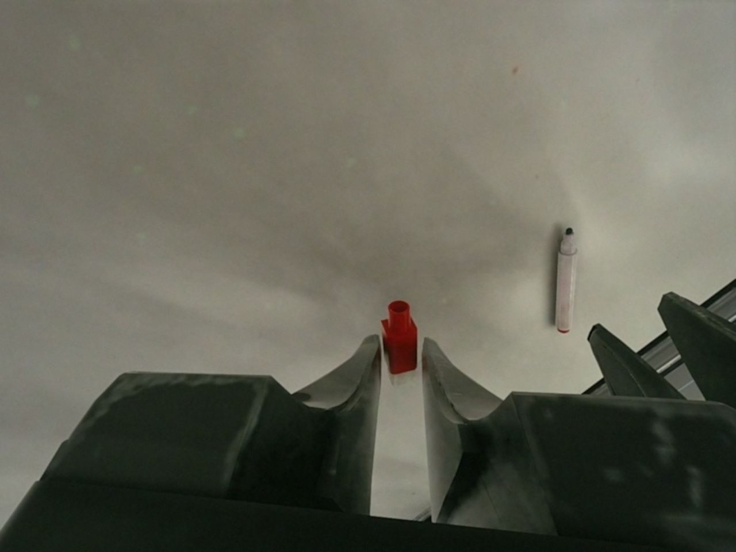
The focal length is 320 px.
Which is nearest the camera out of the red pen cap at (406, 330) and the white pen at (563, 326)?
a: the red pen cap
b: the white pen
a
Please estimate how far the red pen cap at (406, 330) lies from the white pen at (563, 326).
a: 0.145 m
b: 0.289 m
a
Where along the depth axis is pixel (498, 204), counting from the camera?
a: 0.249 m
b: 0.613 m
c: 0.159 m
d: 0.391 m
c
